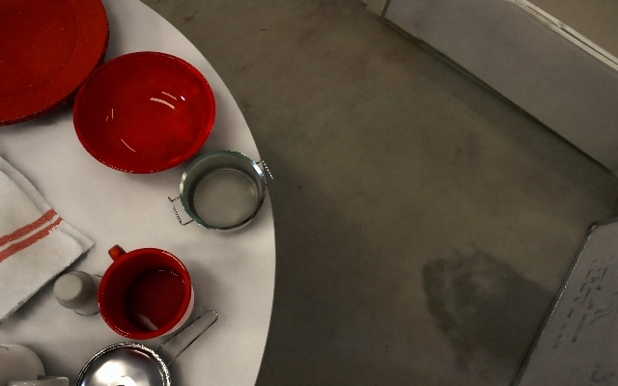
**Estimate the red bowl @ <139, 101>'s real width, not how big it looks in the image. [inches] Roughly is fine. Return JSON.**
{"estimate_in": 6}

**How wide is the metal container @ <240, 191> where the fingers would close on it (inches)? Roughly is fine. Return JSON.**
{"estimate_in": 4}

**Jaw opening for the red mug @ <139, 309> (inches)? Roughly is fine. Return JSON.**
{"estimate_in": 4}

